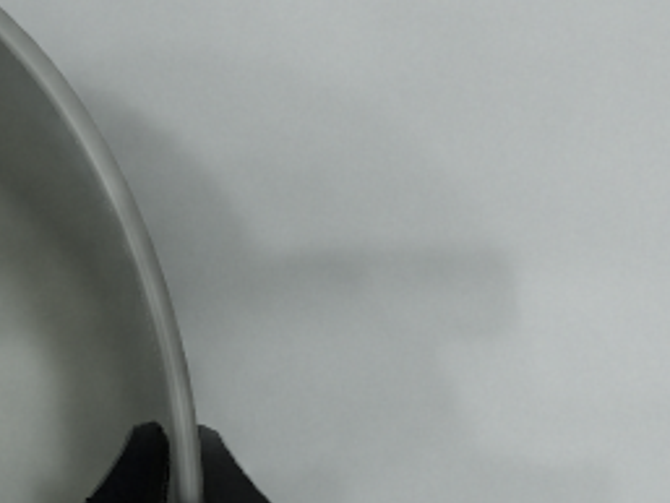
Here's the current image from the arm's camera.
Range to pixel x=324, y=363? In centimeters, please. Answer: around 19 centimeters
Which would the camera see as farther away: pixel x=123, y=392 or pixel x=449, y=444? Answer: pixel x=449, y=444
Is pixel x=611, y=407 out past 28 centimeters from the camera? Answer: no
